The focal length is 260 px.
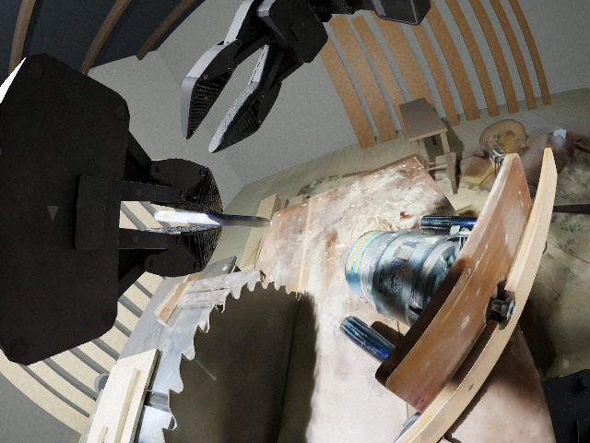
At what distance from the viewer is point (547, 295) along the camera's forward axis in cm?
79.9

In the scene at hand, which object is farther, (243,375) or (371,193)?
(371,193)

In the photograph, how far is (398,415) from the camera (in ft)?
0.793

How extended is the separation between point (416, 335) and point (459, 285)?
0.169ft

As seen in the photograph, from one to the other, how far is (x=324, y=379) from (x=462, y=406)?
0.714ft

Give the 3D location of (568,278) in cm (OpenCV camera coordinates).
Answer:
(145.1, 30.1, 76.8)

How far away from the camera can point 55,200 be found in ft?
0.149

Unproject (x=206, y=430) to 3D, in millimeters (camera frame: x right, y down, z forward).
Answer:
(-95, 223, 197)

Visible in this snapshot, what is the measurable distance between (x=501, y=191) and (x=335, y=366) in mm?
332

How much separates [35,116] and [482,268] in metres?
0.272

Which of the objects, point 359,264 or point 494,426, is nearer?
point 494,426

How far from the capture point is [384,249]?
1.029 ft

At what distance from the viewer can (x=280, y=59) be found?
21.5 cm

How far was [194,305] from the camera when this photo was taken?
2.212 ft

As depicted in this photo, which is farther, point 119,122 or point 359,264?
point 359,264

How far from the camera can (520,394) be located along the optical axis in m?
0.168

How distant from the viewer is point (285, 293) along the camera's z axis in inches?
18.53
